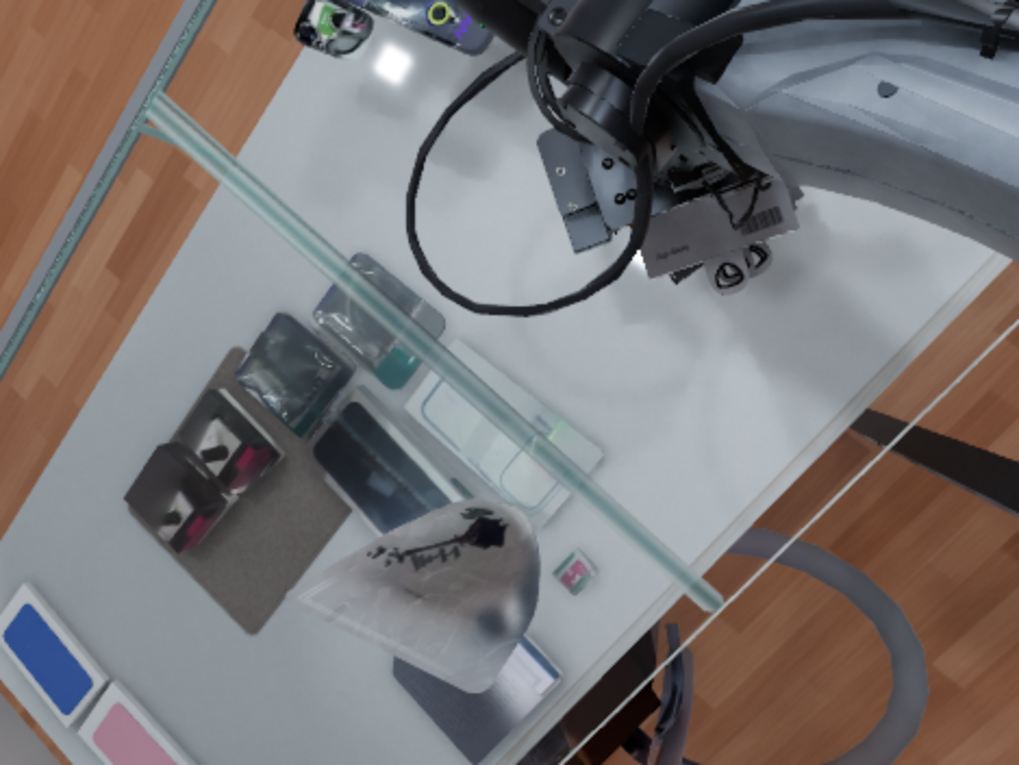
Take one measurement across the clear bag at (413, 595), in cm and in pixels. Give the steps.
Physical size: about 13.8 cm
Endpoints: (386, 651), (462, 499)
Size in pixels = sqrt((462 - 386)^2 + (651 - 499)^2) = 170 px
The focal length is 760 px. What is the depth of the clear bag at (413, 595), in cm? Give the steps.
Depth = focal length * physical size / size in pixels = 760 * 13.8 / 170 = 61.7 cm
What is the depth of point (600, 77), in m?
0.218
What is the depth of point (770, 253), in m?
0.481
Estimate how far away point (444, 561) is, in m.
0.572
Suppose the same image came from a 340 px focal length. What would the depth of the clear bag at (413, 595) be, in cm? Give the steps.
Depth = focal length * physical size / size in pixels = 340 * 13.8 / 170 = 27.6 cm
